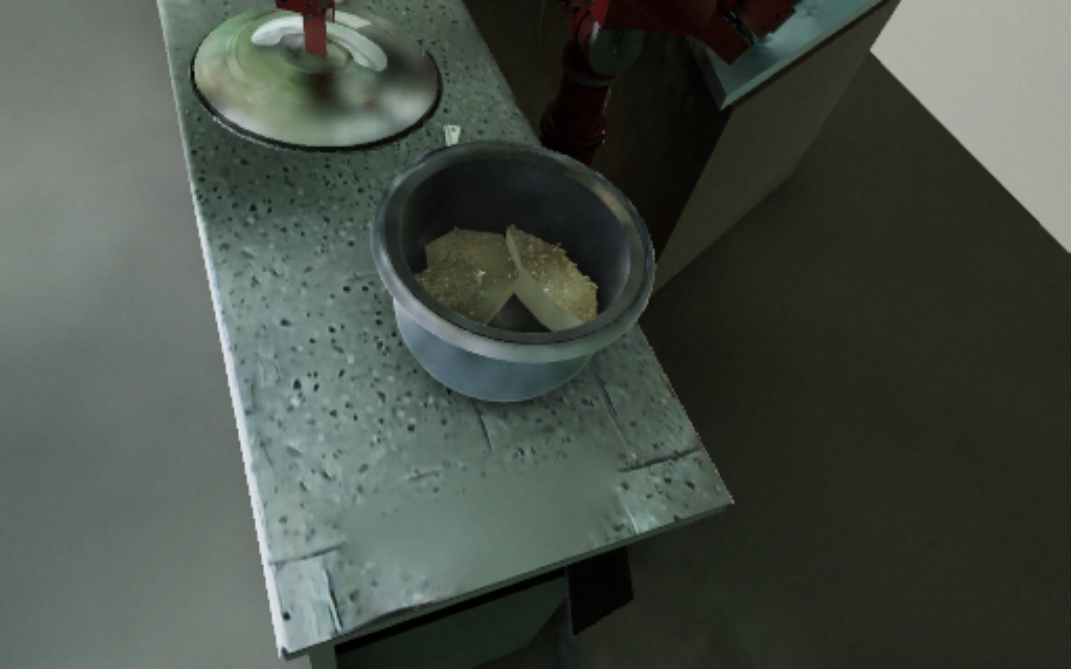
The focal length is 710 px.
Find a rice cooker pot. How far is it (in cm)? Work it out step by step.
Pixel: (515, 191)
Edges: (405, 344), (600, 175)
Size in the image = √((600 − 405)² + (344 − 175)²) = 258 px
Actual size ≈ 30.5 cm
Distance from the camera = focal length × actual size ÷ size in the image = 710 × 30.5 ÷ 258 = 83.9 cm
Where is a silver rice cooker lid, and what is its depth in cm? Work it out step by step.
Pixel: (367, 105)
Edges: (190, 80), (442, 80)
Size in the image = 442 − 190 = 252 px
Actual size ≈ 28.0 cm
Distance from the camera = focal length × actual size ÷ size in the image = 710 × 28.0 ÷ 252 = 78.9 cm
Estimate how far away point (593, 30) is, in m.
1.336
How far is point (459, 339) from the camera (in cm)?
68.1
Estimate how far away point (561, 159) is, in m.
0.862
